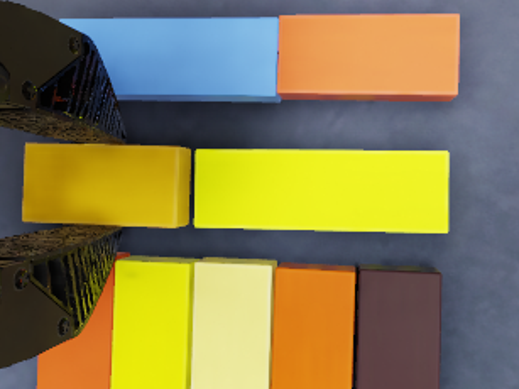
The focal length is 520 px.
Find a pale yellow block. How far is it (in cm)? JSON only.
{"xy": [222, 356], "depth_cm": 18.7}
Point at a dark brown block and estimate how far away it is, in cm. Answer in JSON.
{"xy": [386, 345], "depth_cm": 18.0}
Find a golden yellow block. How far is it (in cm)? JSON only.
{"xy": [98, 198], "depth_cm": 18.4}
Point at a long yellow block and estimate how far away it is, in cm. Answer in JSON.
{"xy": [252, 188], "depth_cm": 18.7}
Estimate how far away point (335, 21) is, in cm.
18.5
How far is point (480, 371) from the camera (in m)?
0.190
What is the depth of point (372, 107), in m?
0.197
